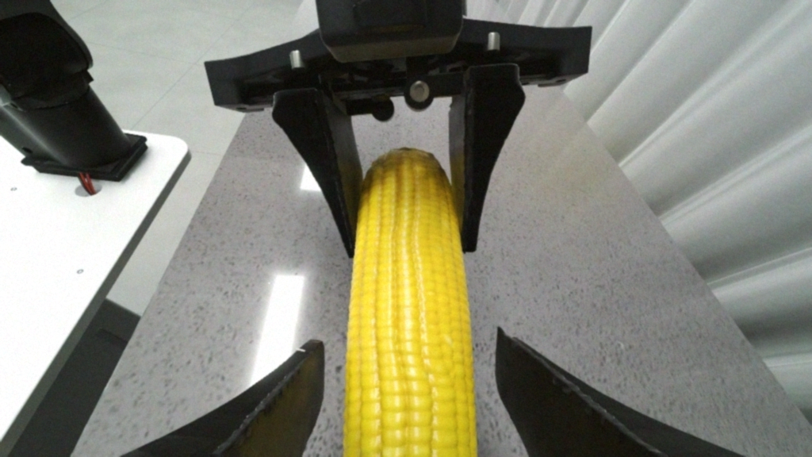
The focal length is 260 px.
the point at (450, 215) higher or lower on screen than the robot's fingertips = higher
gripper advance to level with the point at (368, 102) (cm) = 4
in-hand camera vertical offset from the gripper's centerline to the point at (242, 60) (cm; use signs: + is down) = -11
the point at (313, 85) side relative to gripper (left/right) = left
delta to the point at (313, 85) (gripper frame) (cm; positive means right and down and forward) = [-4, -10, 2]
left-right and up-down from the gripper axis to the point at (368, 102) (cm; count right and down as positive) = [-2, -10]
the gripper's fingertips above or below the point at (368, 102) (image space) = below
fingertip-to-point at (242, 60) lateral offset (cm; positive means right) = -6
